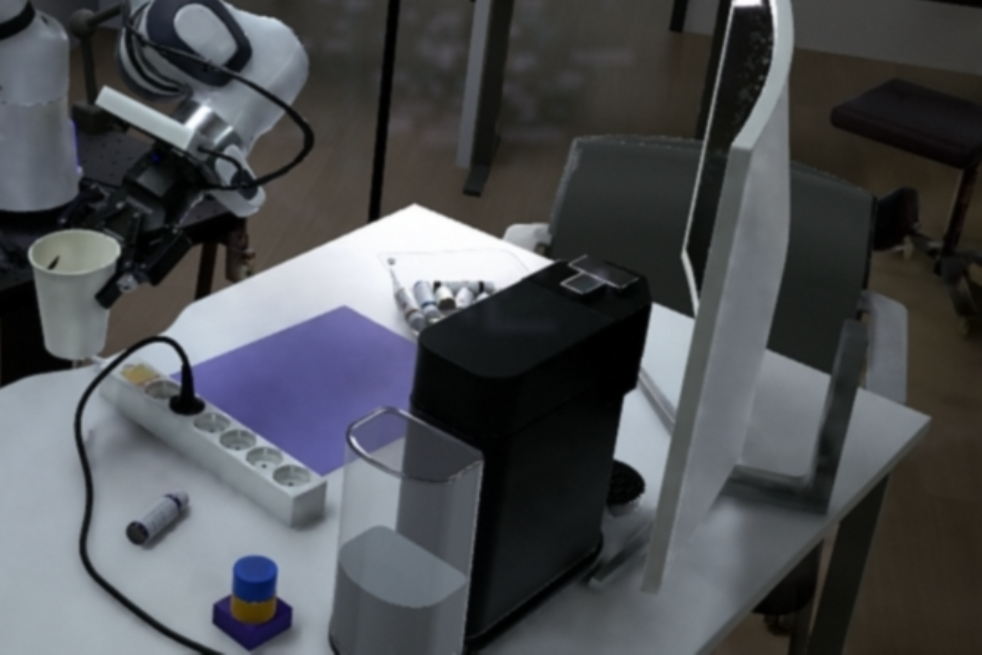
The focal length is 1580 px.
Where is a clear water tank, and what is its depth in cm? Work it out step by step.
Pixel: (432, 522)
Endpoints: (339, 527), (473, 540)
Apparent size = √((473 − 339)² + (540 − 527)²) = 135 px
Physical size ≈ 11.8 cm
Depth = focal length × physical size / apparent size = 1580 × 11.8 / 135 = 138.1 cm
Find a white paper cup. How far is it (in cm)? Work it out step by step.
Pixel: (70, 326)
Endpoints: (74, 230), (74, 359)
Apparent size = 359 − 230 = 129 px
Physical size ≈ 13.0 cm
Depth = focal length × physical size / apparent size = 1580 × 13.0 / 129 = 159.2 cm
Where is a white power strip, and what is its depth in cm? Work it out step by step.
Pixel: (140, 397)
Endpoints: (199, 466), (232, 417)
Apparent size = √((232 − 199)² + (466 − 417)²) = 59 px
Physical size ≈ 6.1 cm
Depth = focal length × physical size / apparent size = 1580 × 6.1 / 59 = 163.4 cm
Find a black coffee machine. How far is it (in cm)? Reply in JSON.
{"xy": [544, 401], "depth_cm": 139.1}
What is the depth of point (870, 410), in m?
1.92
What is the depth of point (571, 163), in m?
2.40
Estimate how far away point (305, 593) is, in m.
1.51
